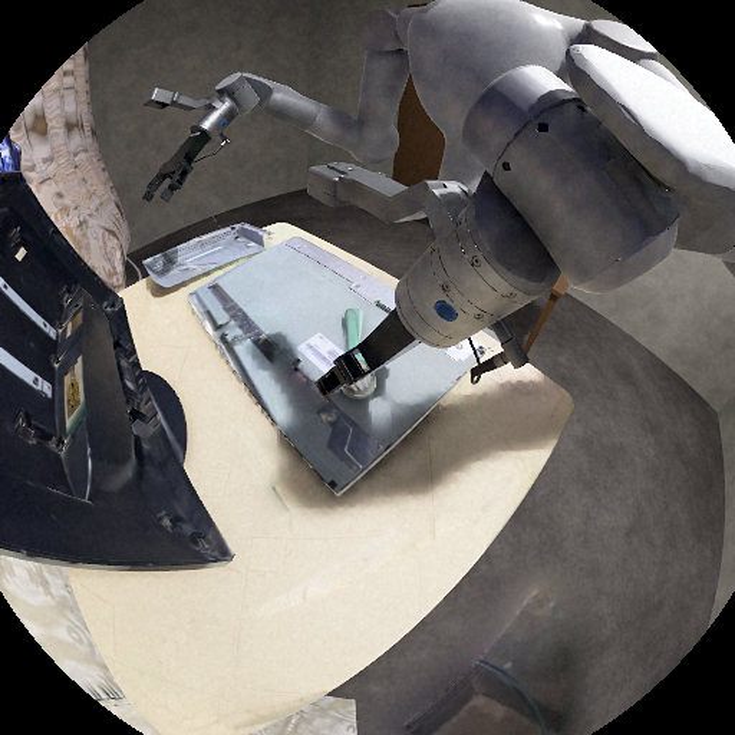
What's the depth of the surface at <534, 497> in this frame (cm)? Answer in a sentence.
From the lens, the surface at <534, 497> is about 85.7 cm away.
Work out how far the grey perforated cover @ <167, 274> is from the camera's viewpoint. (Unit: cm) Answer in a sentence.
The camera sees the grey perforated cover @ <167, 274> at a depth of 52.0 cm.
Can you measure the grey perforated cover @ <167, 274> to the green handled brush @ <353, 330> (cm)? Answer in a sentence.
The estimated distance from the green handled brush @ <353, 330> to the grey perforated cover @ <167, 274> is 46.4 cm.
